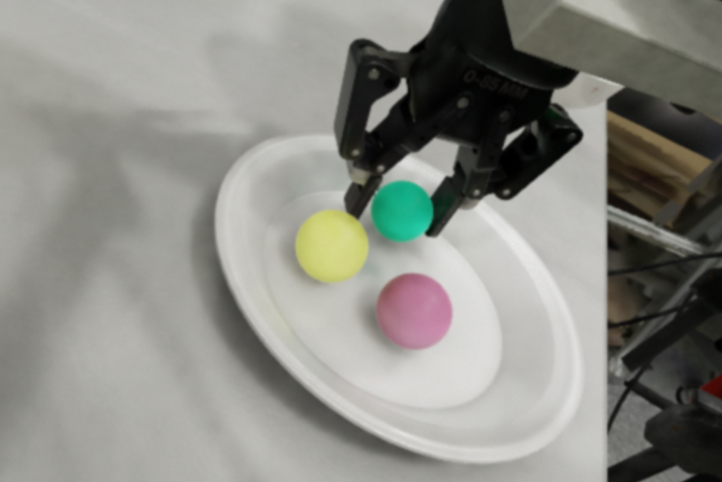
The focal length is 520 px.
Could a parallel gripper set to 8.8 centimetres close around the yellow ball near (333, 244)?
Yes.
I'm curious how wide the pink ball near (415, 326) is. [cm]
3.8 centimetres, roughly.
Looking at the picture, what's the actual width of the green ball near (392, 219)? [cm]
I'd put it at 3.8 centimetres.
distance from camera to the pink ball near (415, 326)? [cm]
Close to 25.5 centimetres.
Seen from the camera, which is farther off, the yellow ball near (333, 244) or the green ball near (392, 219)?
The green ball is farther.
